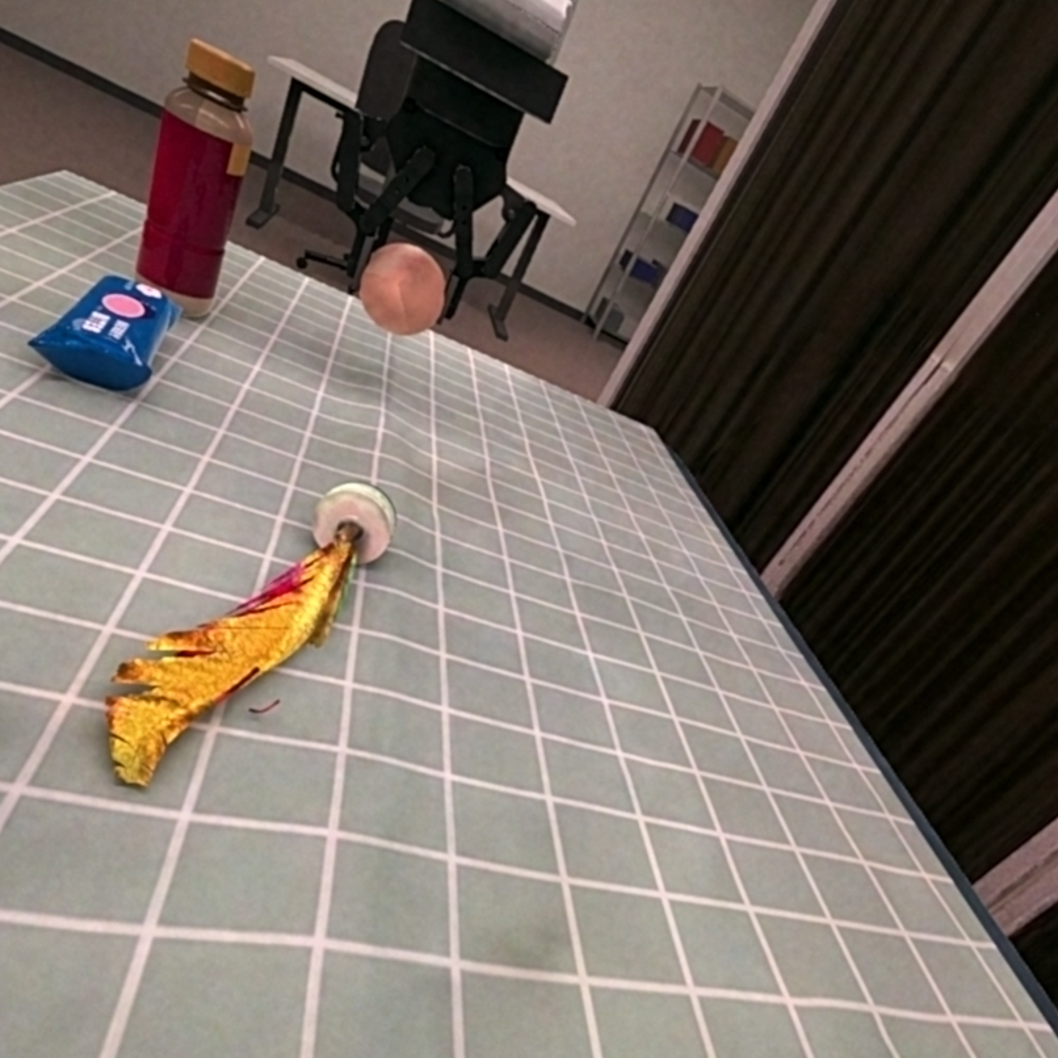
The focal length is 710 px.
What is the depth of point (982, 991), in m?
0.34
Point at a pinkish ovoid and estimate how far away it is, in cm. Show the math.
Pixel: (395, 282)
Opposite edges: (359, 290), (443, 290)
Apparent size = 443 - 359 = 84 px
Real size ≈ 5.8 cm
Depth = focal length · real size / apparent size = 710 · 5.8 / 84 = 49.0 cm
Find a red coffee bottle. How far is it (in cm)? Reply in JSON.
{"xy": [190, 127], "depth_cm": 46.4}
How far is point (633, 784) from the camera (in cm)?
34.3
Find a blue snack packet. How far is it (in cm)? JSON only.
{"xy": [101, 335], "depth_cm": 39.3}
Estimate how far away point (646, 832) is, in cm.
32.1
